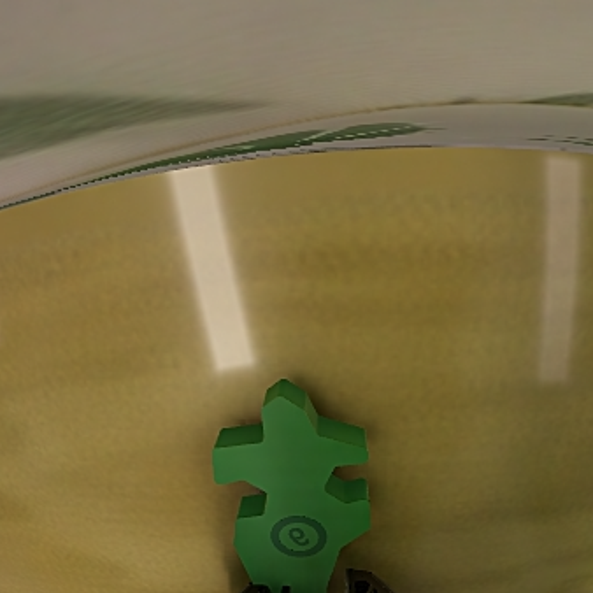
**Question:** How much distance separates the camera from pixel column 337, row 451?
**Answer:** 0.083 m

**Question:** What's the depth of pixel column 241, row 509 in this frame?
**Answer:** 0.091 m

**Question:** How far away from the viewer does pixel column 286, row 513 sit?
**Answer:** 0.087 m

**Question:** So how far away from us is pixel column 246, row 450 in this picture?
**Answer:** 0.084 m

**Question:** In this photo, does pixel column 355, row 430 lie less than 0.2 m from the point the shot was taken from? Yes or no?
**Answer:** yes

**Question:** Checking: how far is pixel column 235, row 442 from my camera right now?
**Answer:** 0.085 m

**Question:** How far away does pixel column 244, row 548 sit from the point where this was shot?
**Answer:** 0.091 m

